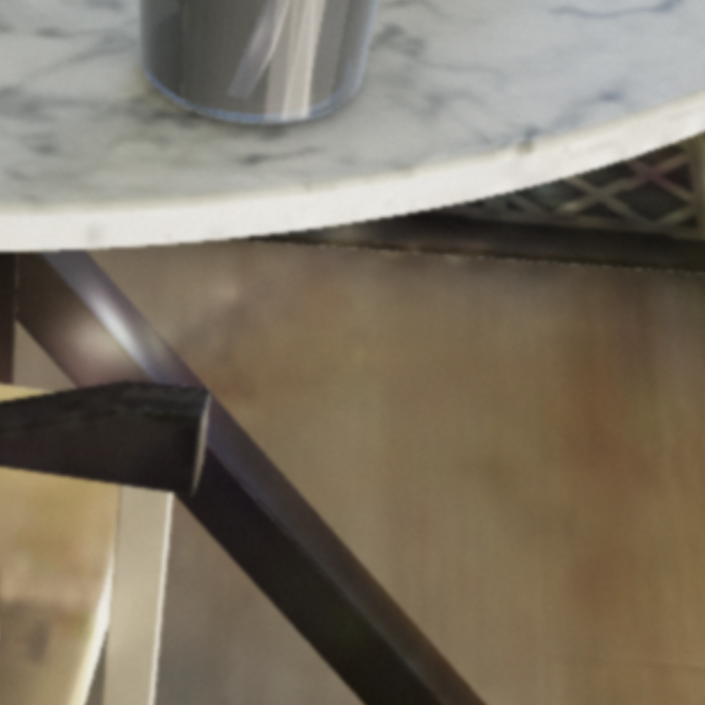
> Is the point at (152, 184) less than 1.1 meters out from the lens? Answer in JSON.
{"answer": false}
> What's the z-distance of the point at (90, 76) from the camera in meters? Answer in JSON.
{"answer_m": 1.40}
> how far apart the point at (152, 184) and the point at (65, 40)
Give it in meters. Answer in JSON.
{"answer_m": 0.10}
> Could you estimate how much farther the point at (369, 104) is from the camera than the point at (145, 493) in meters? Answer in JSON.
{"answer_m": 0.22}
> Estimate the camera's range to the point at (463, 147). Give it in meters. Answer in JSON.
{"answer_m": 1.39}
